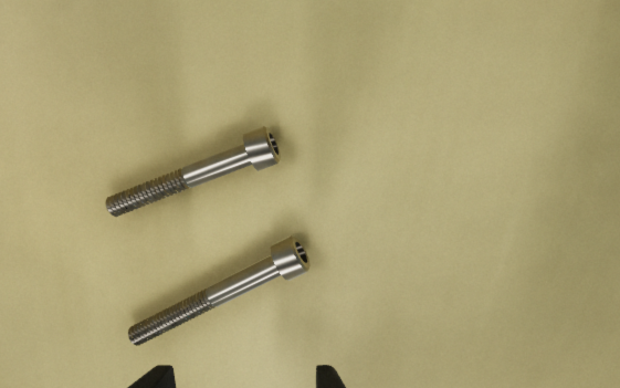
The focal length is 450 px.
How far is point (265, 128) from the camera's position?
93mm

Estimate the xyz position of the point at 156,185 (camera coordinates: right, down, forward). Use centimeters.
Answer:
(-3.3, -0.2, 9.7)

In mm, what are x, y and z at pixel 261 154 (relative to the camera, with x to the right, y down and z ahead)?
(-10, -8, 92)

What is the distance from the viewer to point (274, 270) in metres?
0.10

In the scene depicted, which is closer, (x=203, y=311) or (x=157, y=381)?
(x=157, y=381)

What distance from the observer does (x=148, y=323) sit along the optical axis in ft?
0.36

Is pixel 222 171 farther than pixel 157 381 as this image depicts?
Yes

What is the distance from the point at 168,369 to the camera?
0.262 feet

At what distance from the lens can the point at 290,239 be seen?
0.10 metres

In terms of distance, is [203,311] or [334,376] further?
[203,311]

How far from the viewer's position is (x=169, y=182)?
0.10m

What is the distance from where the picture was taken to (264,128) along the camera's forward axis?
0.306 feet

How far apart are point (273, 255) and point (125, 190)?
0.04m

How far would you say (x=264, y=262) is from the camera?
105 mm

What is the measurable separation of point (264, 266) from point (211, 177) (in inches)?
0.96

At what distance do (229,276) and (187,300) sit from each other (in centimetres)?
1.2
